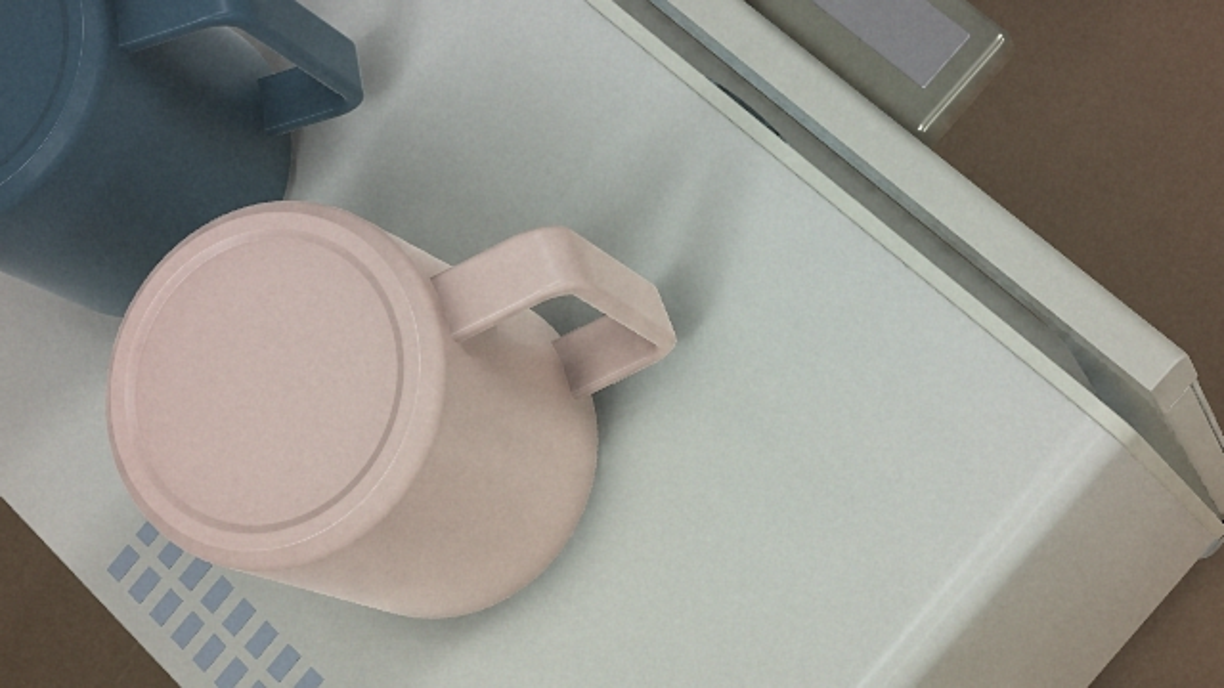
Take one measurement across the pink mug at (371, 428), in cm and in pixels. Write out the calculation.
True size ~ 7.7 cm
Endpoints: (326, 594), (420, 248)
Size in the image = sqrt((420 - 326)**2 + (594 - 248)**2) = 359 px
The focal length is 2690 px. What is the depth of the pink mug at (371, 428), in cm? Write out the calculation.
Depth = focal length * true size / size in the image = 2690 * 7.7 / 359 = 57.7 cm
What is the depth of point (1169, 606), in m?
0.776
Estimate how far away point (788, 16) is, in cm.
64.2
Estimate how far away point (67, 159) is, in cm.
59.3
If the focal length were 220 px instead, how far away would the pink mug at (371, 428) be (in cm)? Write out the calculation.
Depth = focal length * true size / size in the image = 220 * 7.7 / 359 = 4.7 cm
